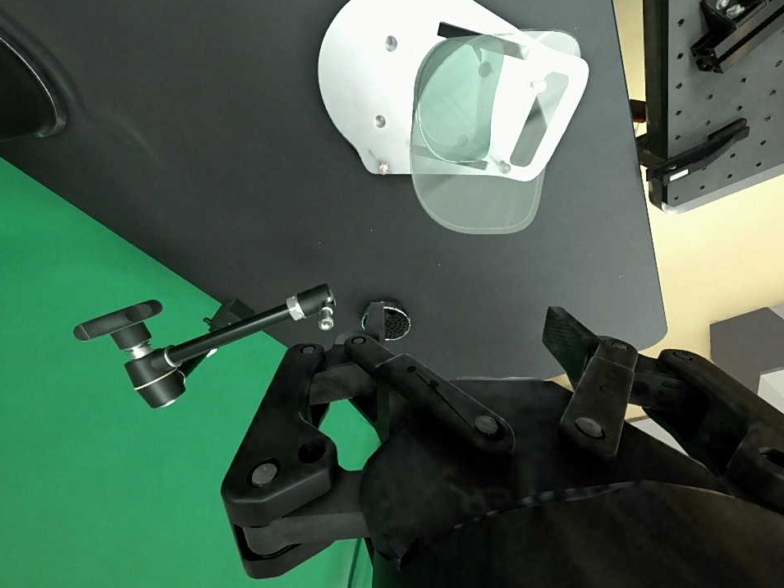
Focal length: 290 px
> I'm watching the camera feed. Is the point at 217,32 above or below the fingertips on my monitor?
above
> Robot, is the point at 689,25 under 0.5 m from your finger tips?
yes
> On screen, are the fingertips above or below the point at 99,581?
above
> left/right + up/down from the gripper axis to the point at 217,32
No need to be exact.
left: 0.23 m, up: 0.21 m
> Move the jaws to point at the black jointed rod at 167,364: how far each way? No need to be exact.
left: 0.29 m, down: 0.12 m
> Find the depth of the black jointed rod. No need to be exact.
approximately 0.32 m
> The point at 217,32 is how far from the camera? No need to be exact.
approximately 0.30 m
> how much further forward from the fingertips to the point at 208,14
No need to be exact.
approximately 0.21 m
